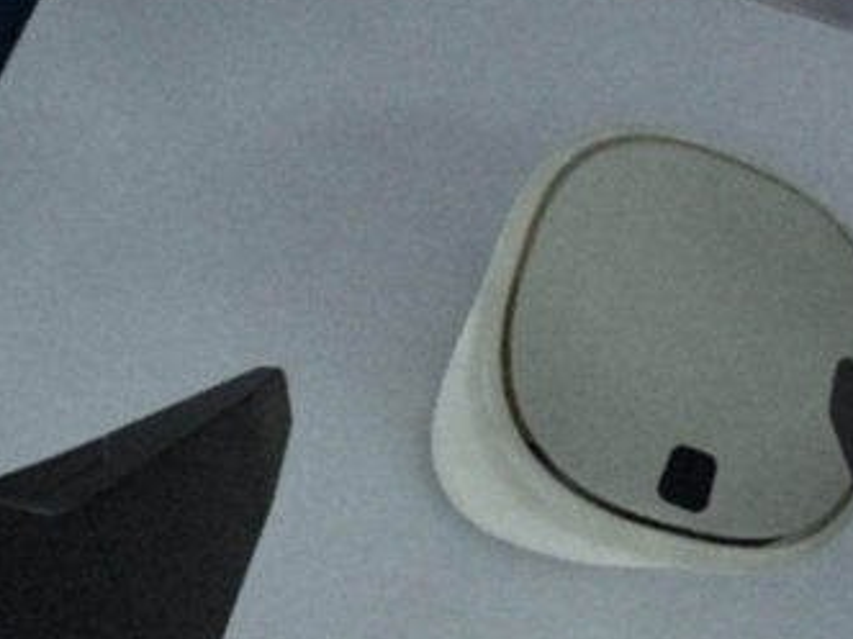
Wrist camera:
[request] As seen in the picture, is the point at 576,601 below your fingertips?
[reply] Yes.
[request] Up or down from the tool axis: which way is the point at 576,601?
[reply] Down.
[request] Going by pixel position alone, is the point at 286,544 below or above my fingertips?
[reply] Below.
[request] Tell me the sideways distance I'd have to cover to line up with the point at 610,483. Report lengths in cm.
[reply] Right by 1.6 centimetres.
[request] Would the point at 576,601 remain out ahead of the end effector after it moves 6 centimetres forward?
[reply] Yes.
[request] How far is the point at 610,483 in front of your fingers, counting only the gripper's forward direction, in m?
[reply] 0.051 metres.
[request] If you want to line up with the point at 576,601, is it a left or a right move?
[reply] Right.
